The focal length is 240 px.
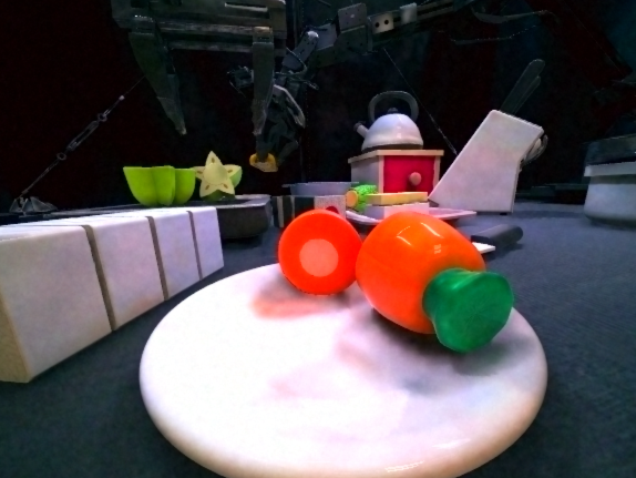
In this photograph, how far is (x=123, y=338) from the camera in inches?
3.19

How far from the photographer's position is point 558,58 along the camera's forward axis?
60.0 cm

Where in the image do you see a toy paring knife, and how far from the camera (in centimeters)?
[482,241], 15.0 centimeters

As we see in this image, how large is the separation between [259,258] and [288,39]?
68.8cm

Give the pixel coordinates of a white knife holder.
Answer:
(488,161)

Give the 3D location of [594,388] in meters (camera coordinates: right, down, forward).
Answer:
(0.062, 0.033, 0.051)

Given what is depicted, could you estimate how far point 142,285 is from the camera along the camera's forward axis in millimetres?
94

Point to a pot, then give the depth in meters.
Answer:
(635, 195), 0.201 meters

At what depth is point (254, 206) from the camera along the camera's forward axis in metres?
0.197

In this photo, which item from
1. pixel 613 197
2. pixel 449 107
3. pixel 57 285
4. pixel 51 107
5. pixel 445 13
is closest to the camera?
pixel 57 285

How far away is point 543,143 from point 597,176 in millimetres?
84

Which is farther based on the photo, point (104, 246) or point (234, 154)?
point (234, 154)

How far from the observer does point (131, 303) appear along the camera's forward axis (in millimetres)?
90

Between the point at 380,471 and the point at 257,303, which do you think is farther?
the point at 257,303

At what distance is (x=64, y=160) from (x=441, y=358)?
778 mm

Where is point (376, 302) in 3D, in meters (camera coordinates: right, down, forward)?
(0.016, 0.018, 0.067)

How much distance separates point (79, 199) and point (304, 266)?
0.712 meters

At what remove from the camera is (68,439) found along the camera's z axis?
1.89 inches

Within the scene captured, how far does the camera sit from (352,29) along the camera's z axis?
40.4 centimetres

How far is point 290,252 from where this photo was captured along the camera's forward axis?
9.6 centimetres
